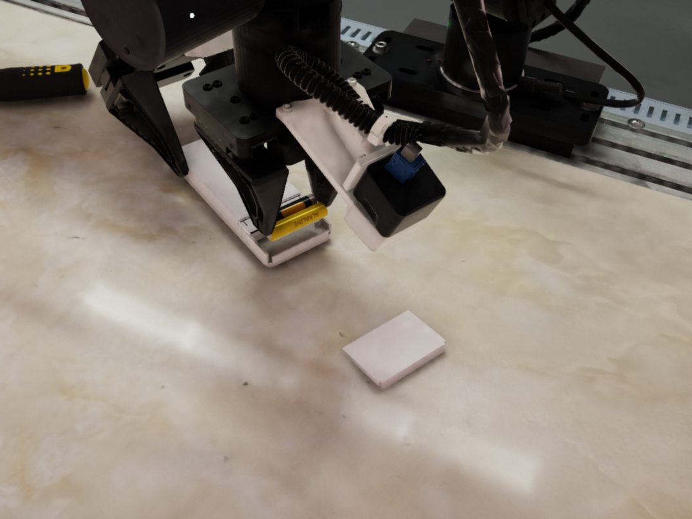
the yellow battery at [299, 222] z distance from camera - 49 cm
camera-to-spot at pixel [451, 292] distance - 49 cm
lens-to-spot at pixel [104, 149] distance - 58 cm
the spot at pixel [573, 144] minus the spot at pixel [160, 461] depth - 19 cm
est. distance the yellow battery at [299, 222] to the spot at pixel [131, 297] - 12 cm
